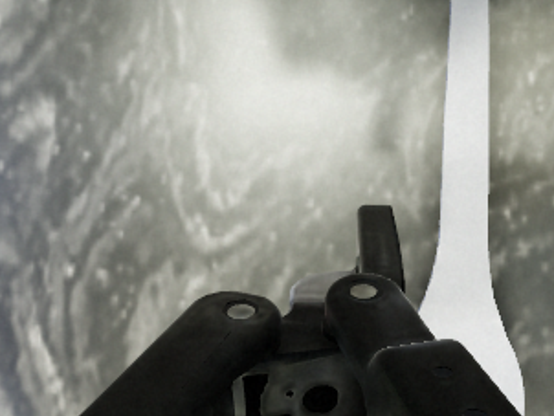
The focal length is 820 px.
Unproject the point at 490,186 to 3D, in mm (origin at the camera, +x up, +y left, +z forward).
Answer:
(6, -54, 202)

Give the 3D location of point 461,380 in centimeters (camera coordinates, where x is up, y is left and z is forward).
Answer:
(-2.0, -2.1, 9.2)

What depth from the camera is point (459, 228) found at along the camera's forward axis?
0.649ft

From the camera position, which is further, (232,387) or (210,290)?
(210,290)

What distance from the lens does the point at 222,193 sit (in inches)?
8.17

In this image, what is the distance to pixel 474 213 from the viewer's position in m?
0.197

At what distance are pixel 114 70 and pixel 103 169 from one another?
2.5 centimetres

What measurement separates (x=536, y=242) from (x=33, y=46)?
0.135m

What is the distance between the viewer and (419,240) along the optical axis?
0.207 metres

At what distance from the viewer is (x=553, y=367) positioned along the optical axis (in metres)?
0.212

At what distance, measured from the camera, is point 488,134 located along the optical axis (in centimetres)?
19.9

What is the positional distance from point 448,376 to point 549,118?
121 millimetres

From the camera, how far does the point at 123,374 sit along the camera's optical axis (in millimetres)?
104

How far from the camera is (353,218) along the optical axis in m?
0.207

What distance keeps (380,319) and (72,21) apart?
4.85 inches

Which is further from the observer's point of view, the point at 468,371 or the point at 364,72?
the point at 364,72

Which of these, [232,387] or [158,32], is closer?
[232,387]

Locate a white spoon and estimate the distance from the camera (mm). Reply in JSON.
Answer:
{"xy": [446, 295], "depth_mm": 202}
